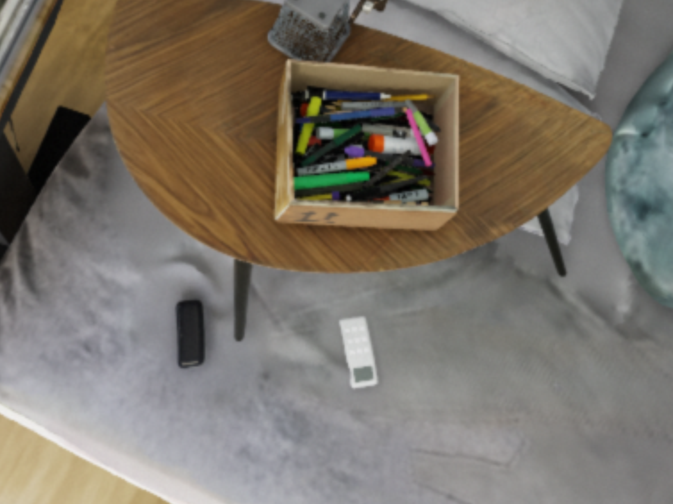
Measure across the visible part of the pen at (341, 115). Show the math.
Actual size ≈ 15.4 cm
Edge pixels: (296, 120), (406, 109)
Apparent size = √((406 - 296)² + (120 - 109)²) = 111 px
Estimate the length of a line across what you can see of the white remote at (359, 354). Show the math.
Actual size ≈ 13.1 cm
Edge pixels: (353, 318), (365, 385)
Apparent size = √((365 - 353)² + (385 - 318)²) = 68 px
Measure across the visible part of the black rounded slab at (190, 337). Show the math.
Actual size ≈ 12.2 cm
Edge pixels: (189, 300), (192, 367)
Apparent size = √((192 - 189)² + (367 - 300)²) = 67 px
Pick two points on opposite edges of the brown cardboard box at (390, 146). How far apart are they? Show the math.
Actual size ≈ 24.5 cm
Edge pixels: (277, 140), (458, 150)
Apparent size = √((458 - 277)² + (150 - 140)²) = 181 px
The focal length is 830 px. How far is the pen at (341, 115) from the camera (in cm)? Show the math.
Depth = focal length × actual size / apparent size = 830 × 15.4 / 111 = 115.2 cm
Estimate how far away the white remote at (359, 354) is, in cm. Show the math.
Depth = focal length × actual size / apparent size = 830 × 13.1 / 68 = 159.9 cm
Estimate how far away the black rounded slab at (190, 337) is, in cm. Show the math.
Depth = focal length × actual size / apparent size = 830 × 12.2 / 67 = 151.1 cm
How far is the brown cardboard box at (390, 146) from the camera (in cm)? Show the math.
Depth = focal length × actual size / apparent size = 830 × 24.5 / 181 = 112.3 cm
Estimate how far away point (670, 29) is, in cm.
205.2
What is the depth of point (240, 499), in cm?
151.1
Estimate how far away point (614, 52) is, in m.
1.99
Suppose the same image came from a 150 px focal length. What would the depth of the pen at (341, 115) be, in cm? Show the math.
Depth = focal length × actual size / apparent size = 150 × 15.4 / 111 = 20.8 cm
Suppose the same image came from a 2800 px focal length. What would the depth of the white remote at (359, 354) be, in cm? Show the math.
Depth = focal length × actual size / apparent size = 2800 × 13.1 / 68 = 539.4 cm
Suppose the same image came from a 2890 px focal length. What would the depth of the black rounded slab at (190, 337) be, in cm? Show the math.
Depth = focal length × actual size / apparent size = 2890 × 12.2 / 67 = 526.2 cm
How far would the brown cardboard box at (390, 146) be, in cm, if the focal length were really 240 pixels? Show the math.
Depth = focal length × actual size / apparent size = 240 × 24.5 / 181 = 32.5 cm
